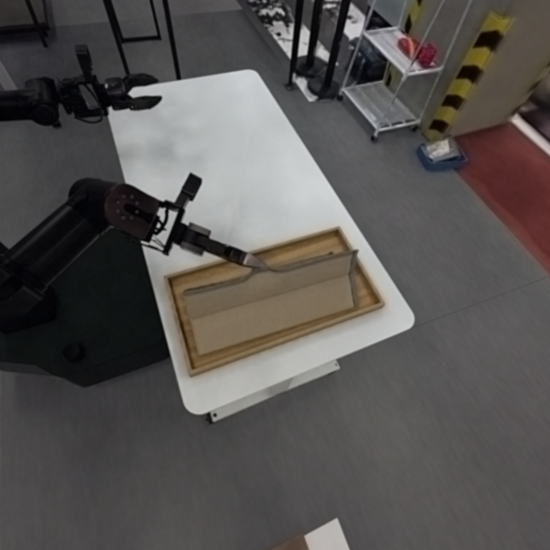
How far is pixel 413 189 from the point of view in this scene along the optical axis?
86.76 inches

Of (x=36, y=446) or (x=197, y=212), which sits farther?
(x=36, y=446)

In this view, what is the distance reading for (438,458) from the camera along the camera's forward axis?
1.40 meters

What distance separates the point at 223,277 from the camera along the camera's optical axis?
0.85 metres

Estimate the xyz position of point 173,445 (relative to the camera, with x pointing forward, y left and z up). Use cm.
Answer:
(135.0, 41.8, -69.8)

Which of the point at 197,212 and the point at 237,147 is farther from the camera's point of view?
the point at 237,147

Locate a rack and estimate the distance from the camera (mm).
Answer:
(404, 71), 2037 mm

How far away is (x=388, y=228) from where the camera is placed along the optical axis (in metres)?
2.02

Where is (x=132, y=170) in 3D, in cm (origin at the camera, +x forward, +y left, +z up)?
(102.7, 44.7, 32.6)

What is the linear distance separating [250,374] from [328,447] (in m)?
0.86

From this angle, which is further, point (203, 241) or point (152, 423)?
point (152, 423)

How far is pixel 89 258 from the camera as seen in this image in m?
1.39

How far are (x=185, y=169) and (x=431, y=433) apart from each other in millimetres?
1473

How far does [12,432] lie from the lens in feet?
4.37

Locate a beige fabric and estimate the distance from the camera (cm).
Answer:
[285,286], 76.2 cm

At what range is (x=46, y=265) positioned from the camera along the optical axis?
1.677ft

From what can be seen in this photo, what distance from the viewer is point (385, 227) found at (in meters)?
2.02

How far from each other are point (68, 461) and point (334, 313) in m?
1.25

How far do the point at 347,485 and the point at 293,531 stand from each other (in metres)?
0.27

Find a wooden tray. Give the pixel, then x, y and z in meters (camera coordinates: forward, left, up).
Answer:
(280,245), at (0.895, -0.014, 0.082)
